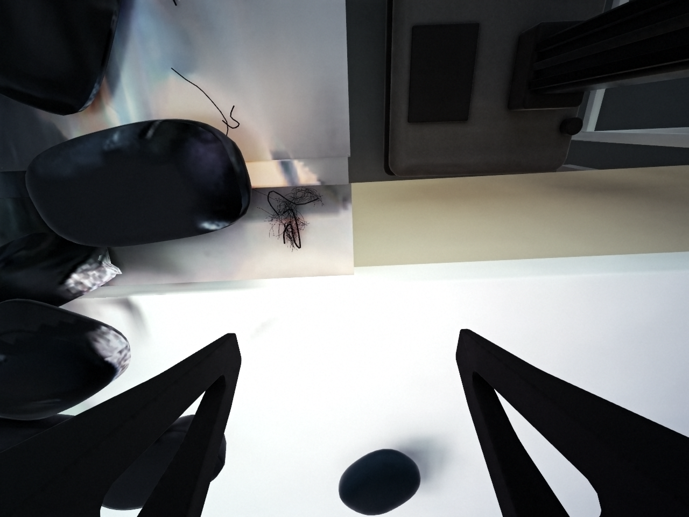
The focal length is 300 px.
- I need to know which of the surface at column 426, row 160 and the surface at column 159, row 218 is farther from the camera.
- The surface at column 426, row 160.
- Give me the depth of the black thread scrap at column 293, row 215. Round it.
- 24 centimeters.
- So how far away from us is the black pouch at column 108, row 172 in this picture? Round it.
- 20 centimeters.
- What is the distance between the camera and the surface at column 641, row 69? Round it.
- 42 centimeters.
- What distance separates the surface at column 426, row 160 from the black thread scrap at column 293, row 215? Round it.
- 65 centimeters.
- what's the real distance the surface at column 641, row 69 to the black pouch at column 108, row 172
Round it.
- 64 centimeters.
